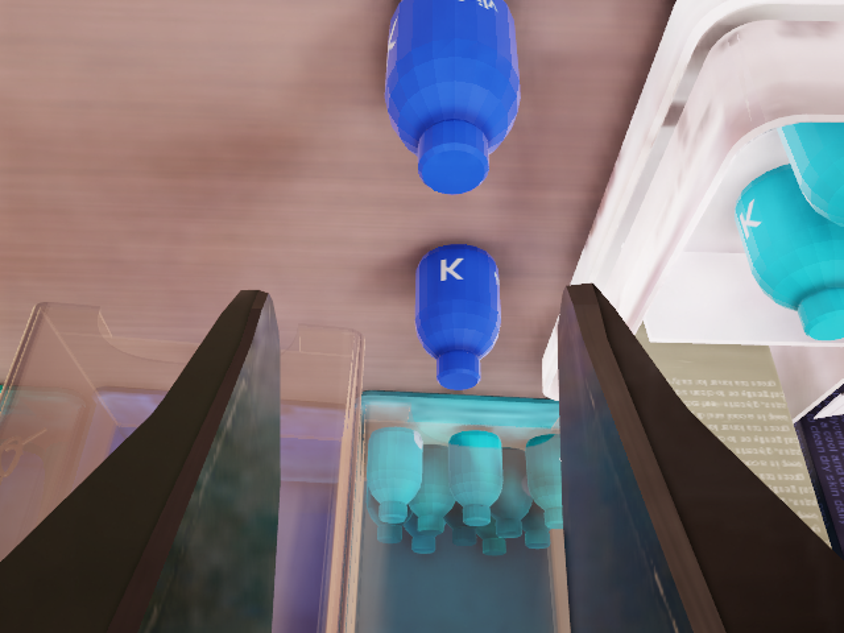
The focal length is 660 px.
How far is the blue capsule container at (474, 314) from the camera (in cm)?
19.6
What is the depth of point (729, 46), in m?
0.133
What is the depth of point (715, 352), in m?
0.209
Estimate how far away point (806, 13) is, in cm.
13.4
